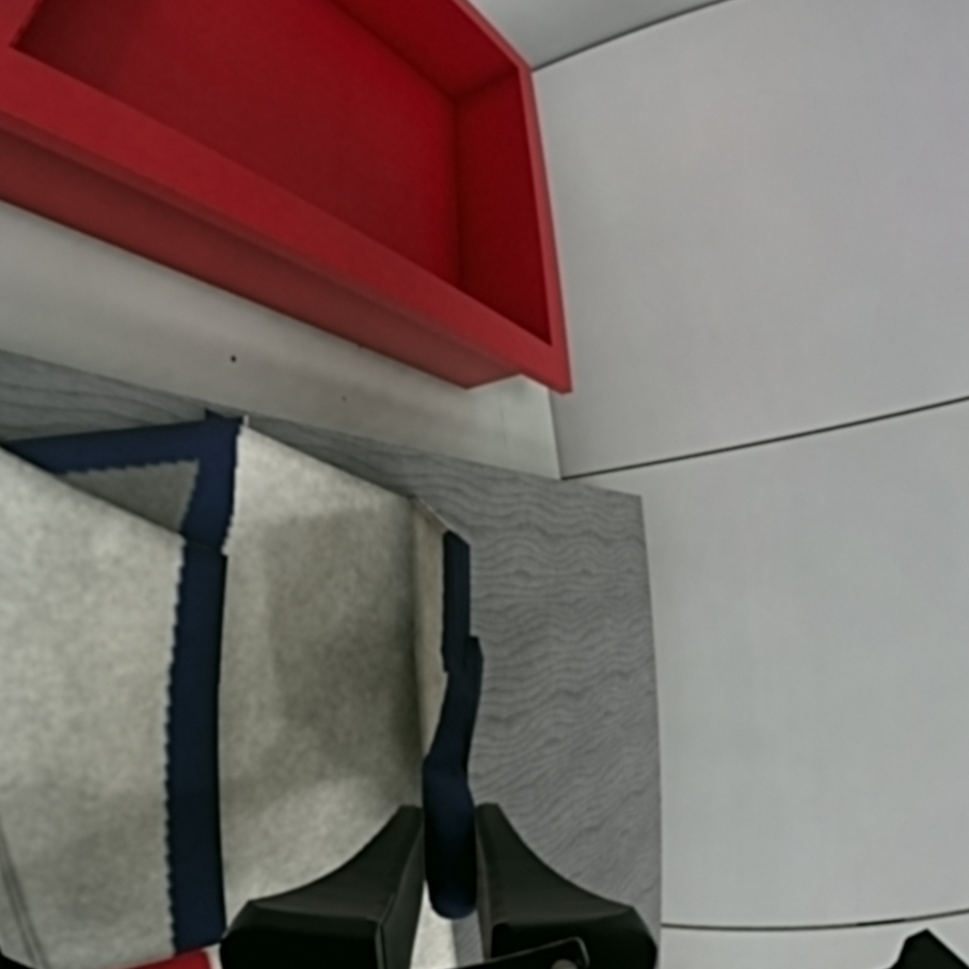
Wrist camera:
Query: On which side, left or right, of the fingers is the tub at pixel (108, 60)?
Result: Left.
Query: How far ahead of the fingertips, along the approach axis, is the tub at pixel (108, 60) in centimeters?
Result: 5.6 cm.
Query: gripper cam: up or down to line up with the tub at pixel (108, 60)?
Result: Up.
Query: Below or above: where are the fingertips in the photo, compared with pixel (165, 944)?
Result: Above.
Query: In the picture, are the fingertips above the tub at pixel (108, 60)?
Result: No.
